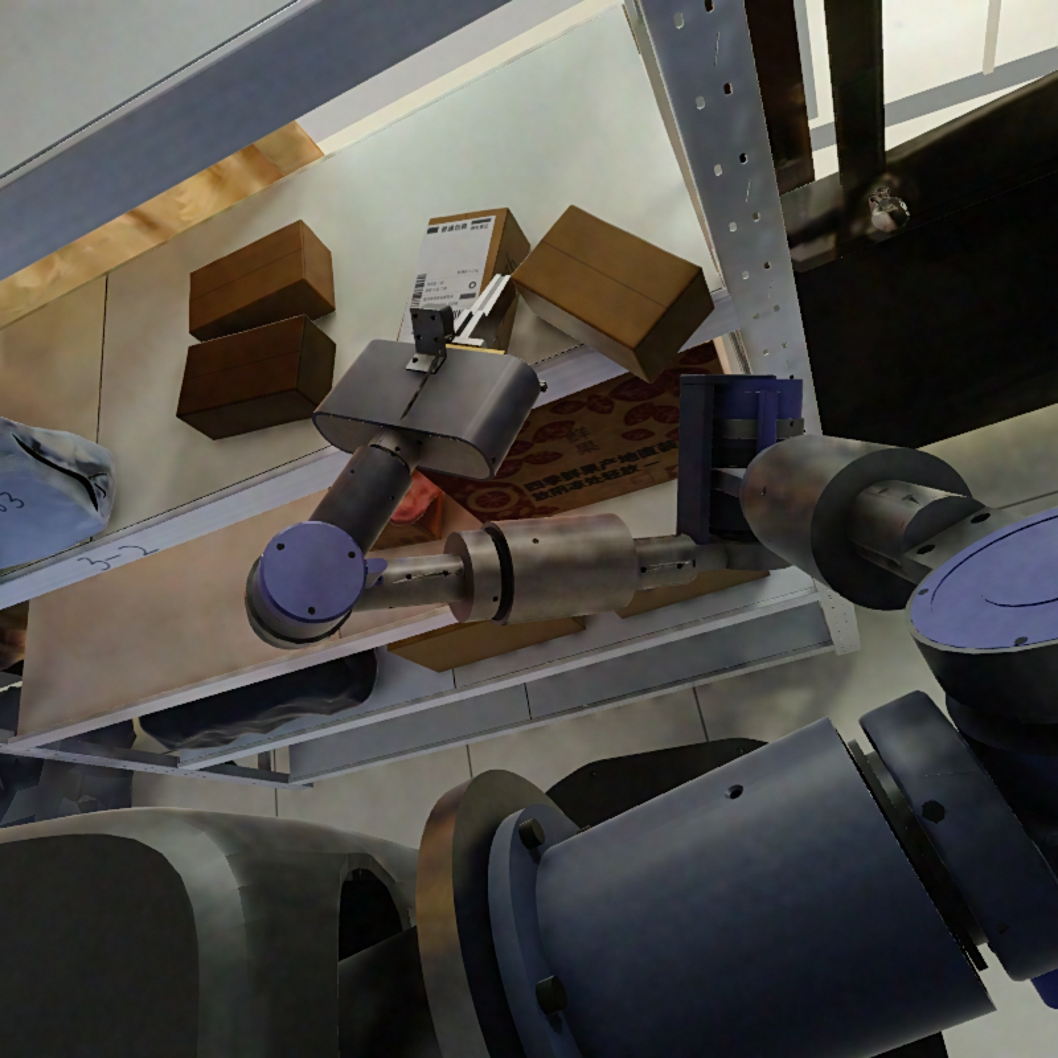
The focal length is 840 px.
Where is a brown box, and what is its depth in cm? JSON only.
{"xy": [213, 386], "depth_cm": 83.4}
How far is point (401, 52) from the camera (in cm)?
46.6
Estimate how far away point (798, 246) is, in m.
1.259
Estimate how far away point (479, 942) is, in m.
0.275
